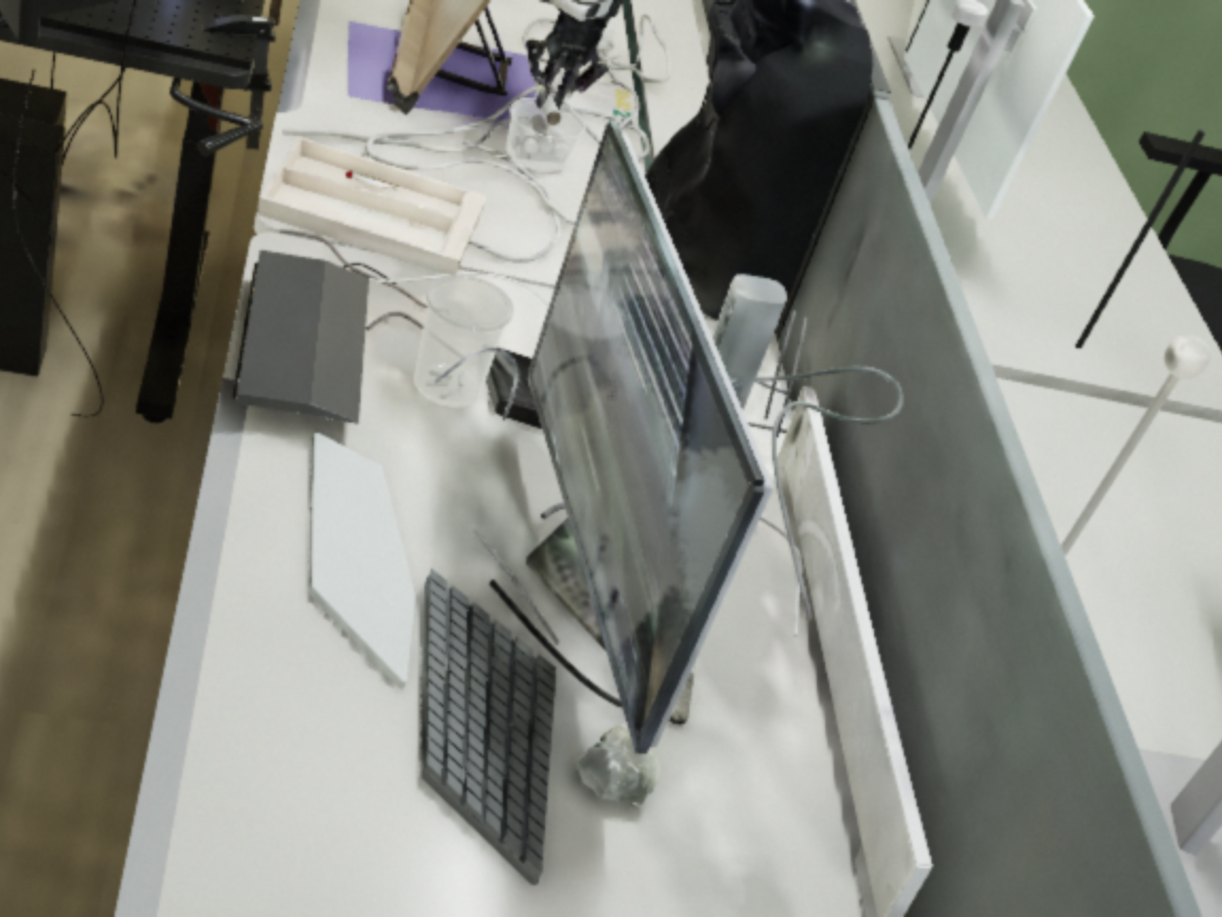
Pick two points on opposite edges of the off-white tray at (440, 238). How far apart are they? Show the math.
Real size ≈ 29.3 cm
Edge pixels: (274, 174), (470, 236)
Apparent size = √((470 − 274)² + (236 − 174)²) = 206 px
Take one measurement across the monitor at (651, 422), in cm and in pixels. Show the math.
Real size ≈ 50.6 cm
Edge pixels: (630, 738), (665, 225)
Apparent size = √((665 − 630)² + (738 − 225)²) = 514 px
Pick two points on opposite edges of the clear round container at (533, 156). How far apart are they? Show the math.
Real size ≈ 10.5 cm
Edge pixels: (509, 128), (574, 143)
Apparent size = √((574 − 509)² + (143 − 128)²) = 67 px
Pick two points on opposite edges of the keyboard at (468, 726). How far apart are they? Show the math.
Real size ≈ 13.3 cm
Edge pixels: (422, 725), (551, 729)
Apparent size = √((551 − 422)² + (729 − 725)²) = 129 px
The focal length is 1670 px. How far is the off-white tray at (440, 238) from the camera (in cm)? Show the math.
Depth = focal length × real size / apparent size = 1670 × 29.3 / 206 = 237.5 cm
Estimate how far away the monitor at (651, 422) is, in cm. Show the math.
Depth = focal length × real size / apparent size = 1670 × 50.6 / 514 = 164.4 cm
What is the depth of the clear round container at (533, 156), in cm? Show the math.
Depth = focal length × real size / apparent size = 1670 × 10.5 / 67 = 261.7 cm
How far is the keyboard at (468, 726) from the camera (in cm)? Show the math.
Depth = focal length × real size / apparent size = 1670 × 13.3 / 129 = 172.2 cm
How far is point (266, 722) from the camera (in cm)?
166.2
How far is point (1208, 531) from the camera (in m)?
2.345
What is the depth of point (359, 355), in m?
2.085
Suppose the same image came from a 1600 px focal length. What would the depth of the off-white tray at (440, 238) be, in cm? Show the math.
Depth = focal length × real size / apparent size = 1600 × 29.3 / 206 = 227.6 cm
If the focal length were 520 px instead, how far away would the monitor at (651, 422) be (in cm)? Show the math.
Depth = focal length × real size / apparent size = 520 × 50.6 / 514 = 51.2 cm
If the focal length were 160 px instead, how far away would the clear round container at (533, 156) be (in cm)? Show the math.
Depth = focal length × real size / apparent size = 160 × 10.5 / 67 = 25.1 cm
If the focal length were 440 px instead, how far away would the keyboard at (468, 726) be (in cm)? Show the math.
Depth = focal length × real size / apparent size = 440 × 13.3 / 129 = 45.4 cm
